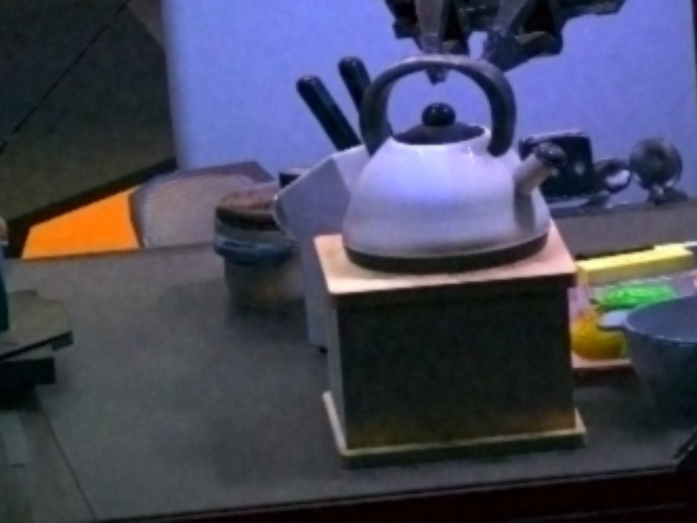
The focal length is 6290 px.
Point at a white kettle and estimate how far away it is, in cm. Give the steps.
Position in the image: (391, 221)
Endpoints: (442, 275), (474, 57)
Size in the image = sqrt((474 - 442)**2 + (275 - 57)**2) = 220 px
Real size ~ 13.3 cm
Depth = focal length * real size / size in the image = 6290 * 13.3 / 220 = 380.3 cm
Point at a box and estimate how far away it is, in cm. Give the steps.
Position in the image: (498, 387)
Endpoints: (327, 353), (570, 336)
Size in the image = sqrt((570 - 327)**2 + (353 - 336)**2) = 244 px
Real size ~ 15.2 cm
Depth = focal length * real size / size in the image = 6290 * 15.2 / 244 = 391.8 cm
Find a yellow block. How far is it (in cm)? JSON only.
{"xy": [586, 276], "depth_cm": 406.4}
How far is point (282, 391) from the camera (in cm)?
395.8
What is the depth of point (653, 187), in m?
4.394
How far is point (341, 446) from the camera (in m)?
3.781
